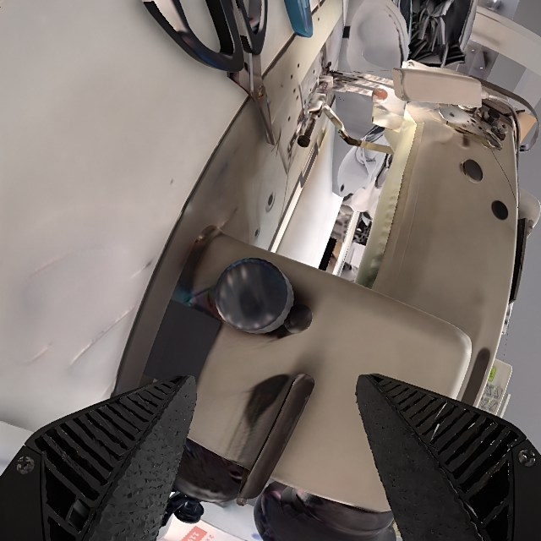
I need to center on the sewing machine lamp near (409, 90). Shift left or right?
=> right
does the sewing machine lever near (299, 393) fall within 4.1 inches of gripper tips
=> yes
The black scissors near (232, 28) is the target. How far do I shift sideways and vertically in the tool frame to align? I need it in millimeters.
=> left by 21 millimeters and up by 151 millimeters
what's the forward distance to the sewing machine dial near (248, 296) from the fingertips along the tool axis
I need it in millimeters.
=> 54 millimeters
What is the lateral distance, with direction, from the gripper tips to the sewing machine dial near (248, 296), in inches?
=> left by 0.5 inches
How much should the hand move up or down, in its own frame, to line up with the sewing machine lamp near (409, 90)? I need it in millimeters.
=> up by 145 millimeters
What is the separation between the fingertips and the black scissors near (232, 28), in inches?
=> 6.4 inches
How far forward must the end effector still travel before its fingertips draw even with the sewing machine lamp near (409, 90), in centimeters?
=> 10.3 centimeters
